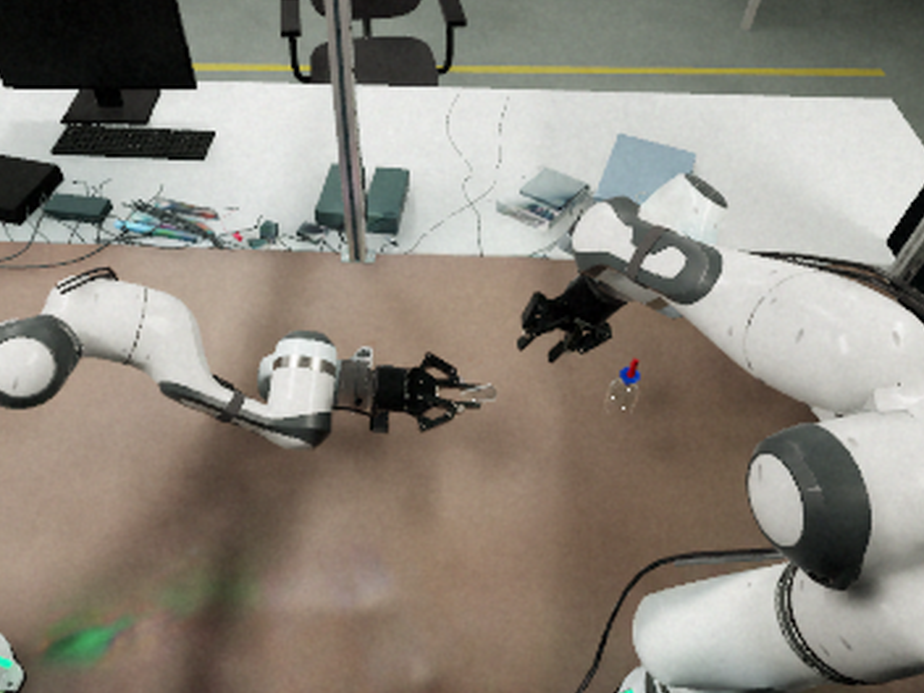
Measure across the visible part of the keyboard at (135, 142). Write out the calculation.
Physical size ≈ 43.1 cm
Endpoints: (58, 139), (209, 145)
Size in pixels = √((209 − 58)² + (145 − 139)²) = 151 px
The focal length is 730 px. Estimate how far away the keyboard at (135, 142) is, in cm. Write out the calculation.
Distance = focal length × physical size ÷ size in pixels = 730 × 43.1 ÷ 151 = 208.4 cm
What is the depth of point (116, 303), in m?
0.94
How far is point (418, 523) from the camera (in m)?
1.27
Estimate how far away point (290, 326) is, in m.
1.58
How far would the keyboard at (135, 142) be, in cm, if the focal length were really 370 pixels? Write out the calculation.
Distance = focal length × physical size ÷ size in pixels = 370 × 43.1 ÷ 151 = 105.6 cm
